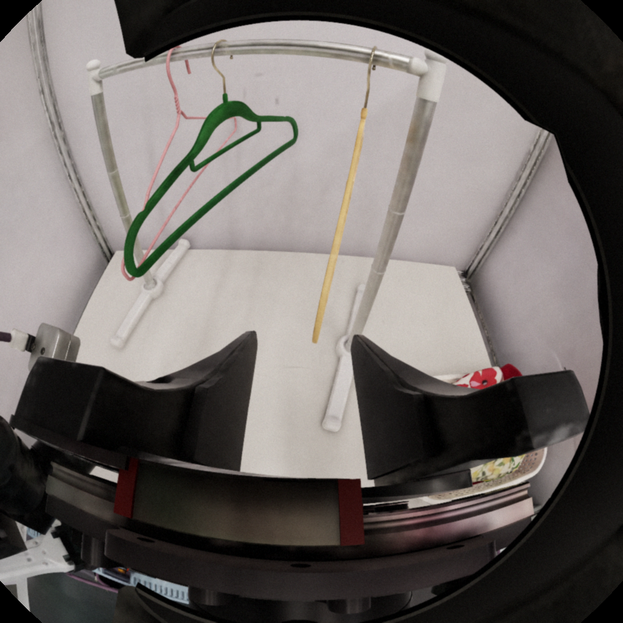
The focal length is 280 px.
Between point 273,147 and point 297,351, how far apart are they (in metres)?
0.456

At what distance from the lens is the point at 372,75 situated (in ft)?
1.352

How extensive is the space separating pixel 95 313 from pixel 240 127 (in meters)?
0.593

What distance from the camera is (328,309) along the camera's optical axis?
672 millimetres

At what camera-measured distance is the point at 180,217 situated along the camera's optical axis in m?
0.698

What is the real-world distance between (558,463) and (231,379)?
0.718 metres

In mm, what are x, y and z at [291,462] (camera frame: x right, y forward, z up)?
(-37, 468, -275)

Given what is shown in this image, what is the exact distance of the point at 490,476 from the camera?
395 mm

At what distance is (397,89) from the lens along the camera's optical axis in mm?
433

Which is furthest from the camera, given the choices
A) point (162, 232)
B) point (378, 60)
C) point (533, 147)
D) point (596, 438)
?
point (162, 232)

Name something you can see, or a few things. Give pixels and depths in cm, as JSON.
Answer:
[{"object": "clothes rack", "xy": [429, 87], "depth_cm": 19.8}, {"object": "yellow hanger", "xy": [332, 264], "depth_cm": 21.6}, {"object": "green hanger", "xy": [238, 106], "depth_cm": 29.5}, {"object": "pink hanger", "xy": [167, 65], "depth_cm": 21.5}]

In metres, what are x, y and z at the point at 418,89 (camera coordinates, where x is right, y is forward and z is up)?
(0.106, 0.208, 0.220)

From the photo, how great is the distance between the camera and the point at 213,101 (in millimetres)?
454

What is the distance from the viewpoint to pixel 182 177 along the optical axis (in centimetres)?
60.0

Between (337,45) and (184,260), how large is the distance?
67.4cm

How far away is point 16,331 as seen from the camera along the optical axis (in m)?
0.135

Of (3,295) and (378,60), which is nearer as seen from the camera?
(378,60)

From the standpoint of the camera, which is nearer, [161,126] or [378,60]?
[378,60]
